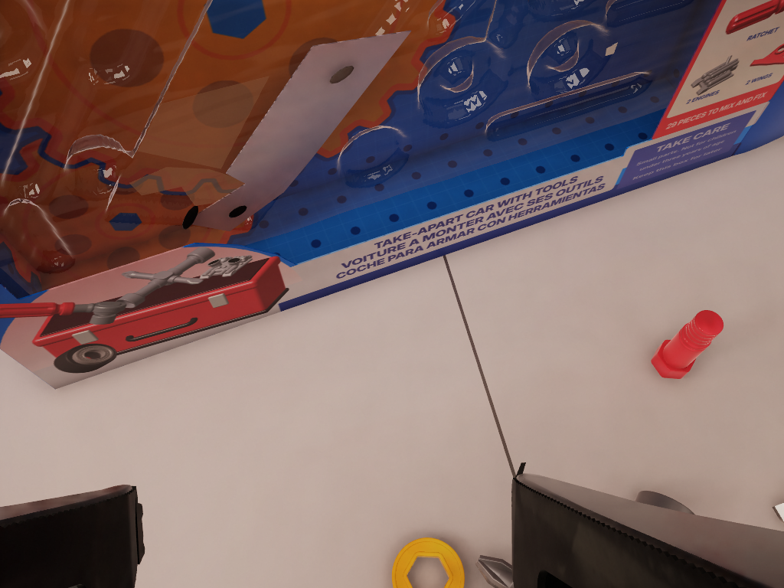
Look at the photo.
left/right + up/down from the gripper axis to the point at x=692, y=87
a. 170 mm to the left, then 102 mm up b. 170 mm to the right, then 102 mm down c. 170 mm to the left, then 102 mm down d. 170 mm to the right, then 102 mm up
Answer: d
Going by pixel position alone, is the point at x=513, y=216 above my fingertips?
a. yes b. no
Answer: a
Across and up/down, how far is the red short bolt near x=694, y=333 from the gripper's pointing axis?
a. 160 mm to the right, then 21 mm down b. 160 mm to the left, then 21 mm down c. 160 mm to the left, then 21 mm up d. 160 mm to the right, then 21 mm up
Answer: a
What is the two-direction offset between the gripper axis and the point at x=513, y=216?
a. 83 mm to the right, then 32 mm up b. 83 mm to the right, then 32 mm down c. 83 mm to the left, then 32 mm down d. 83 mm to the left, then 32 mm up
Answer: a
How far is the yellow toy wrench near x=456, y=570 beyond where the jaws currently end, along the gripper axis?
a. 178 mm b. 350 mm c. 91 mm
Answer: a
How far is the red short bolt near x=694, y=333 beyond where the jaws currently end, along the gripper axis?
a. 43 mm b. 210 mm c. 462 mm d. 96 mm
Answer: b
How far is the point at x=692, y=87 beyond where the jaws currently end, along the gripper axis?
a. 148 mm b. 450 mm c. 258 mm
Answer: c
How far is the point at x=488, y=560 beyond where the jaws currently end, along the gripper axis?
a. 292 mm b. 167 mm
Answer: b
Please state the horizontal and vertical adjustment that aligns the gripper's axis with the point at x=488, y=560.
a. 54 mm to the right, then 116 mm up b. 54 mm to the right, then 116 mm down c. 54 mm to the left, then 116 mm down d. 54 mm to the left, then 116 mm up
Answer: b
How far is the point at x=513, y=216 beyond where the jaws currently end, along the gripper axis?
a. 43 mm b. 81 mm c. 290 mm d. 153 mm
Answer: c
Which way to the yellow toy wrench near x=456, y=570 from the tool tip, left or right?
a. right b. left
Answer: a
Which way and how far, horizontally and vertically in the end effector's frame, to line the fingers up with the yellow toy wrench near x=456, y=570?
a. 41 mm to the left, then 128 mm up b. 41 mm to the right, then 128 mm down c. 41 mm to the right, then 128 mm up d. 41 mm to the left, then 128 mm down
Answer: b
